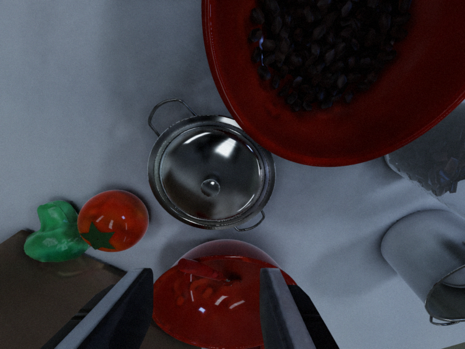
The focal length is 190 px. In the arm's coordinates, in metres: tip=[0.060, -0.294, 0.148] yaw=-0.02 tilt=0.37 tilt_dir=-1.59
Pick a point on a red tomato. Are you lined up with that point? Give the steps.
Red tomato: at (101, 213)
Spot straight below the gripper: (219, 191)
Gap right in the image ≈ -0.106 m
Gap up in the image ≈ -0.032 m
Image right, in the arm's axes = (cos(yaw), sin(yaw)) = (cos(-0.02), sin(-0.02)) = (1.000, -0.020)
Image up, in the arm's axes = (-sin(yaw), cos(yaw)) = (0.020, 1.000)
Move = gap right · image right + gap up · image up = -0.106 · (1.000, -0.020) + (-0.032) · (0.020, 1.000) = (-0.107, -0.030) m
Goal = tip + move = (0.060, -0.294) + (-0.107, -0.030) = (-0.047, -0.324) m
Distance to move = √((-0.107)² + (-0.030)²) = 0.111 m
Lined up (within 0.02 m)? 0.111 ≥ 0.02, so no
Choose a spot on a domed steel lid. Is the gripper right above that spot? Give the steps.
Domed steel lid: at (196, 183)
Spot straight below the gripper: (219, 191)
Gap right in the image ≈ -0.018 m
Gap up in the image ≈ 0.003 m
Image right, in the arm's axes = (cos(yaw), sin(yaw)) = (cos(-0.02), sin(-0.02)) = (1.000, -0.020)
Image up, in the arm's axes = (-sin(yaw), cos(yaw)) = (0.020, 1.000)
Move = gap right · image right + gap up · image up = -0.018 · (1.000, -0.020) + 0.003 · (0.020, 1.000) = (-0.018, 0.003) m
Goal = tip + move = (0.060, -0.294) + (-0.018, 0.003) = (0.042, -0.291) m
Distance to move = √((-0.018)² + 0.003²) = 0.018 m
Lined up (within 0.02 m)? 0.018 < 0.02, so yes
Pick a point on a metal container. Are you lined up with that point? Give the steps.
Metal container: at (186, 106)
Spot straight below the gripper: (219, 191)
Gap right in the image ≈ -0.023 m
Gap up in the image ≈ 0.057 m
Image right, in the arm's axes = (cos(yaw), sin(yaw)) = (cos(-0.02), sin(-0.02)) = (1.000, -0.020)
Image up, in the arm's axes = (-sin(yaw), cos(yaw)) = (0.020, 1.000)
Move = gap right · image right + gap up · image up = -0.023 · (1.000, -0.020) + 0.057 · (0.020, 1.000) = (-0.022, 0.057) m
Goal = tip + move = (0.060, -0.294) + (-0.022, 0.057) = (0.038, -0.237) m
Distance to move = √((-0.022)² + 0.057²) = 0.061 m
Lined up (within 0.02 m)? 0.061 ≥ 0.02, so no
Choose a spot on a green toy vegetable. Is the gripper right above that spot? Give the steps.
Green toy vegetable: at (51, 240)
Spot straight below the gripper: (219, 191)
Gap right in the image ≈ -0.164 m
Gap up in the image ≈ -0.063 m
Image right, in the arm's axes = (cos(yaw), sin(yaw)) = (cos(-0.02), sin(-0.02)) = (1.000, -0.020)
Image up, in the arm's axes = (-sin(yaw), cos(yaw)) = (0.020, 1.000)
Move = gap right · image right + gap up · image up = -0.164 · (1.000, -0.020) + (-0.063) · (0.020, 1.000) = (-0.165, -0.060) m
Goal = tip + move = (0.060, -0.294) + (-0.165, -0.060) = (-0.105, -0.354) m
Distance to move = √((-0.165)² + (-0.060)²) = 0.176 m
Lined up (within 0.02 m)? 0.176 ≥ 0.02, so no
